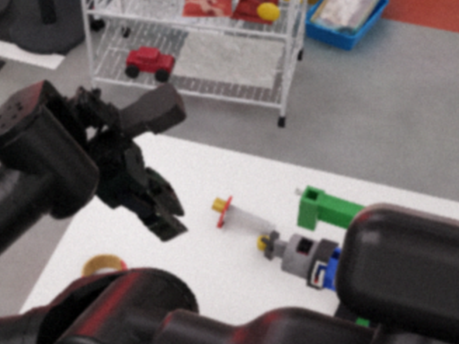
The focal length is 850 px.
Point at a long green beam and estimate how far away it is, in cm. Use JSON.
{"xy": [336, 214], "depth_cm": 113.8}
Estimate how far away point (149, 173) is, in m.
1.135
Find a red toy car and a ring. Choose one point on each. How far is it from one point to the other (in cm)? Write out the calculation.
Red toy car: pixel (160, 70), depth ~ 272.5 cm
Ring: pixel (111, 260), depth ~ 139.1 cm
Difference in the image plane ~ 49.1 cm
Depth difference = 272.5 - 139.1 = 133.4 cm
Distance = sqrt(difference in the image plane**2 + depth difference**2) = sqrt(49.1**2 + 133.4**2) = 142.1 cm
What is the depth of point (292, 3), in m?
2.350
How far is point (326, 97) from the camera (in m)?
2.835
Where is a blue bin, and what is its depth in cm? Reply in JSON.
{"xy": [327, 30], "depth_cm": 296.0}
